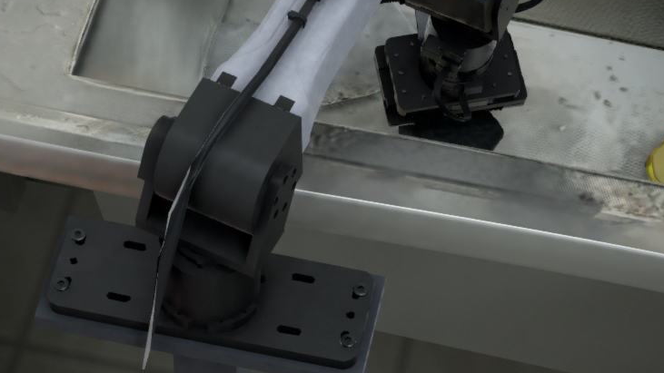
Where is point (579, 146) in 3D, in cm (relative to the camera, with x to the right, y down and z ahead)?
(21.6, -3.5, 208.0)

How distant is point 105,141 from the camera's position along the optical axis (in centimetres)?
158.7

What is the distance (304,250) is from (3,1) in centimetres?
32.2

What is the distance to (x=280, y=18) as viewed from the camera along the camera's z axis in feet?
4.775

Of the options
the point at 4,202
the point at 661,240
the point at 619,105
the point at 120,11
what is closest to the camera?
the point at 661,240

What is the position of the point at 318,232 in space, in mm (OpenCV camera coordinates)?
(-10, 35, 1779)

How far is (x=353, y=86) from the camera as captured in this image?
6.819ft

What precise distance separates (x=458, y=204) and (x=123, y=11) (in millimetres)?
328

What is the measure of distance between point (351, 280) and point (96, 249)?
0.164m

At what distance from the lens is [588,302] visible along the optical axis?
1788mm

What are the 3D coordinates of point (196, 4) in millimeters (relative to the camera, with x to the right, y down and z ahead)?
(-114, -154, 2008)

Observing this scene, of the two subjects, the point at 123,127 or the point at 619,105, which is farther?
the point at 619,105

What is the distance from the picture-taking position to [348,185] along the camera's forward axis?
1569 millimetres

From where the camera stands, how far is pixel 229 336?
4.849 feet

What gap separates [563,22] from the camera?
214.5cm

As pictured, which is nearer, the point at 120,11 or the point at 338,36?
the point at 338,36

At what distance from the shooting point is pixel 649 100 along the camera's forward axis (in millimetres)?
2112

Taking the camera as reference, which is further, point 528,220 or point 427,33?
point 427,33

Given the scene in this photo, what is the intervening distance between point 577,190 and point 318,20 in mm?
234

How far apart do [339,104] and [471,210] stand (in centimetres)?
54.9

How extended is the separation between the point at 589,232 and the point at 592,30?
622 mm

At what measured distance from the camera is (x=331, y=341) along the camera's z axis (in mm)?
1478

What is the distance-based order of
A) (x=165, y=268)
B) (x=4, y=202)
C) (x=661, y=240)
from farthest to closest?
(x=4, y=202), (x=661, y=240), (x=165, y=268)
